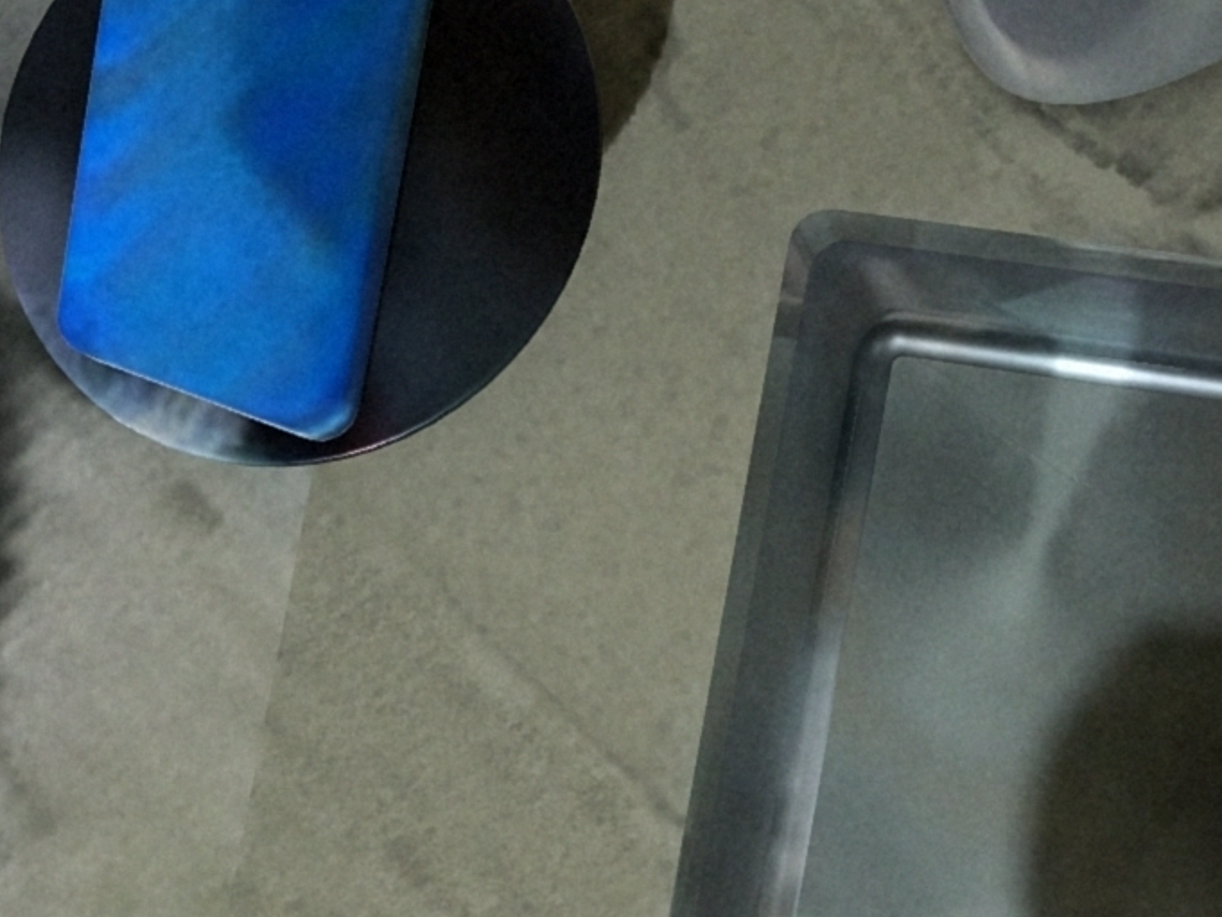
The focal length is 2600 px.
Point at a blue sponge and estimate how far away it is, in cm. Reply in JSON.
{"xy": [185, 214], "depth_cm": 53.5}
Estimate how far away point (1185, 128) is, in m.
0.567
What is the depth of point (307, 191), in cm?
52.9
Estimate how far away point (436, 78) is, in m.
0.545
